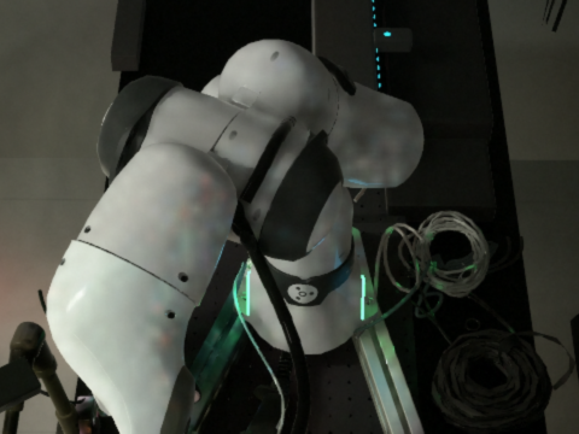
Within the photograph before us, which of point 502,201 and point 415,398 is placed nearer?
point 415,398

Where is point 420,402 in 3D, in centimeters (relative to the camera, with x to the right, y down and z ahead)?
(16.7, 23.7, 164.4)

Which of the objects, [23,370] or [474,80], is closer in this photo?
[23,370]

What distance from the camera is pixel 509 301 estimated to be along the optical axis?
1.75 m

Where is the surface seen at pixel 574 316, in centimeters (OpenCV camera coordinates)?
(58.7, 20.5, 265.6)

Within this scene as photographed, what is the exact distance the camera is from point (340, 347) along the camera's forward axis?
5.529 ft

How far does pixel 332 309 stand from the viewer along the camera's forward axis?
1.59m

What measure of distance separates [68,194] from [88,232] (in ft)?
6.31

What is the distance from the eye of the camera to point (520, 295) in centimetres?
175.9

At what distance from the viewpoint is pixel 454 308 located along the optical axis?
5.724 feet

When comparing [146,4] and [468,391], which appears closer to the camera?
[468,391]

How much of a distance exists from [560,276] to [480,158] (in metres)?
0.91

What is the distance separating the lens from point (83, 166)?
115.55 inches

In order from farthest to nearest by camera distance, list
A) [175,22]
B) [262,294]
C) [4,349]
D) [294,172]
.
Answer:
[4,349]
[175,22]
[262,294]
[294,172]

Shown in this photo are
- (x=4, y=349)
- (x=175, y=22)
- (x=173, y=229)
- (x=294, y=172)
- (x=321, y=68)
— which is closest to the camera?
(x=173, y=229)

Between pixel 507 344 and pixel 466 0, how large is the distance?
2.251 ft

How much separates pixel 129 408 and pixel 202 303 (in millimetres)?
786

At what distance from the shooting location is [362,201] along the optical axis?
1856mm

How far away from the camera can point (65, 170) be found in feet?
9.61

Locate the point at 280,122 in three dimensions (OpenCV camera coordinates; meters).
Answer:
(-0.008, -0.081, 1.101)

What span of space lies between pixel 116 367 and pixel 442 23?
1247 millimetres

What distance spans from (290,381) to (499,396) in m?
0.27

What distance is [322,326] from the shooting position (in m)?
1.60
